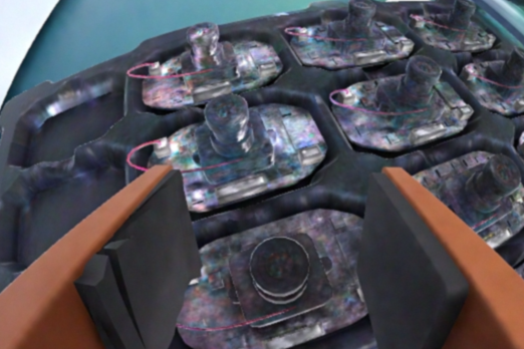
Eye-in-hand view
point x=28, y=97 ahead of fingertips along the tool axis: 3.2 inches.
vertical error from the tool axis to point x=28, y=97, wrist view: Up: 1.2 inches.
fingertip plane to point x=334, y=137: 2.1 inches.
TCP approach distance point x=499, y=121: 2.5 inches.
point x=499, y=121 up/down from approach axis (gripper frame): Up: 0.6 inches.
